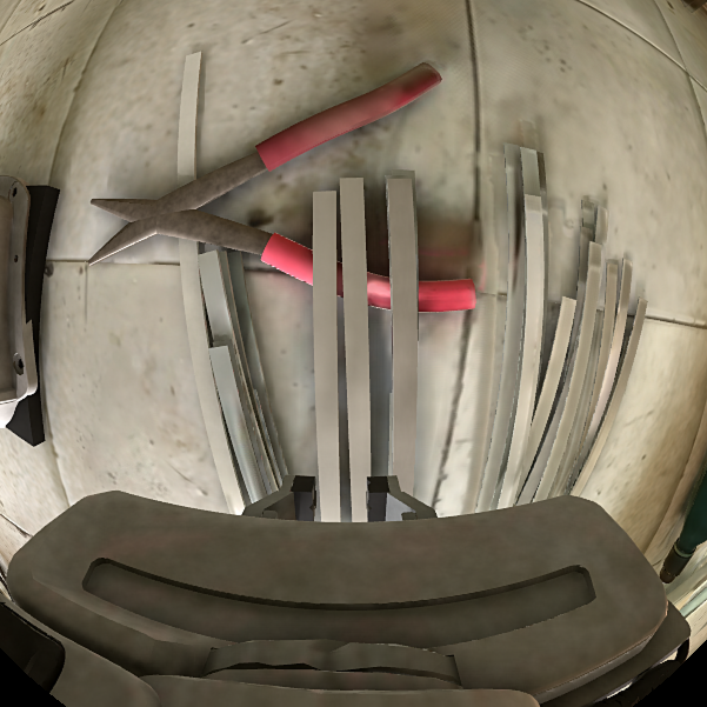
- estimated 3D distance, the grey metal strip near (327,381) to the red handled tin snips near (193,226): 11.1 cm
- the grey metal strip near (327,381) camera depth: 16.6 cm
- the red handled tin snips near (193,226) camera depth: 15.5 cm
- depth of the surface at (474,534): 9.2 cm
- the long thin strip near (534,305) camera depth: 16.5 cm
